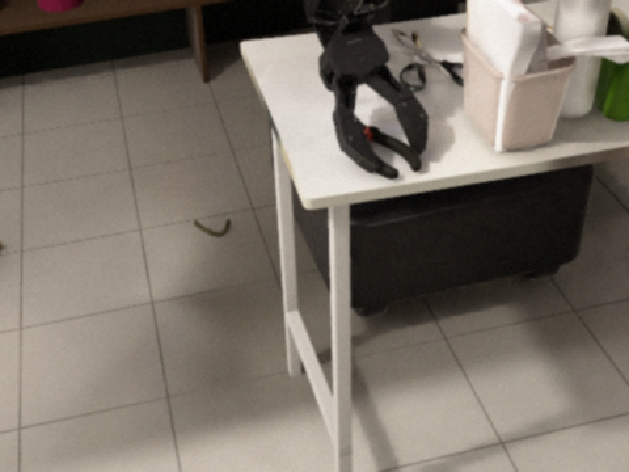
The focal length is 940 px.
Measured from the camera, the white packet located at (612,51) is 1.18 m away.
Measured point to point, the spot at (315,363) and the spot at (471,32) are 0.72 m apart.
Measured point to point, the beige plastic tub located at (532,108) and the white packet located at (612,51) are 0.12 m apart.
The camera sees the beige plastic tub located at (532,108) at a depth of 1.23 m.
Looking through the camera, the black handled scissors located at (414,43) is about 1.52 m away.
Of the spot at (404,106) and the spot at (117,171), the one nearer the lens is the spot at (404,106).
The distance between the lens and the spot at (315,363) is 1.73 m.
